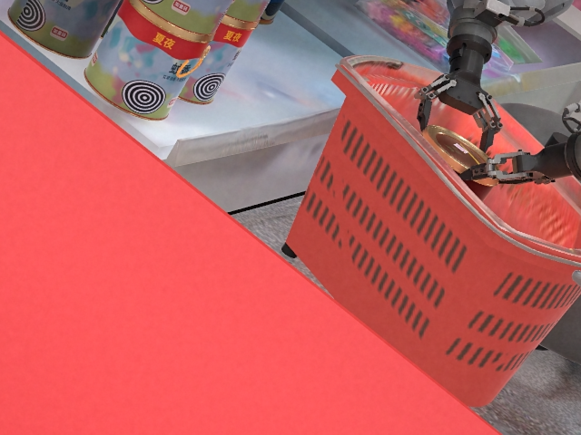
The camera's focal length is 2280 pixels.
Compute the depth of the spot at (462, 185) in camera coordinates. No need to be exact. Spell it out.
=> three hundred twenty-one centimetres
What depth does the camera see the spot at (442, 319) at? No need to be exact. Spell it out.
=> three hundred twenty-six centimetres
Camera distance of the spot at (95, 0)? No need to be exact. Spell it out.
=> three hundred seventeen centimetres
